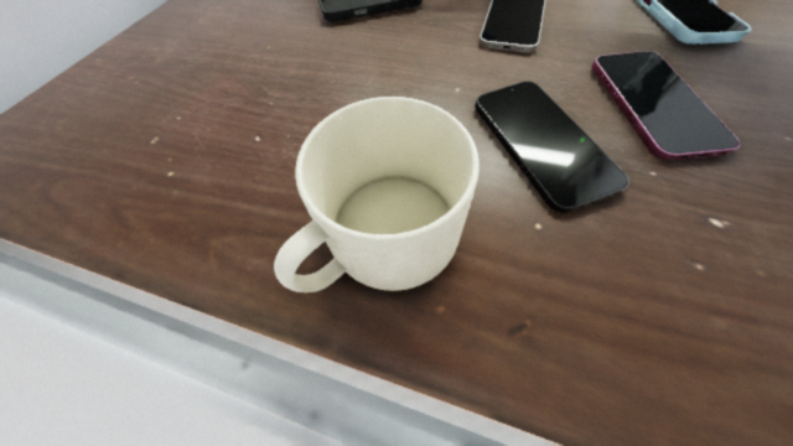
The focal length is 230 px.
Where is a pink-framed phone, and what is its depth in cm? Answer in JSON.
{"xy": [670, 103], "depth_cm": 22.9}
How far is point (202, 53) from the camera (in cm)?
31.8
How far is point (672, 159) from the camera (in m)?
0.209
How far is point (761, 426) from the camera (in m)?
0.130
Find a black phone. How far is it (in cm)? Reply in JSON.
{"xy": [584, 166], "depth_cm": 20.0}
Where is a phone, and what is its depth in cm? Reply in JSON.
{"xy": [701, 19], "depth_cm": 28.9}
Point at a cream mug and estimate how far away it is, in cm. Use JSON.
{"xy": [361, 179], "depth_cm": 19.5}
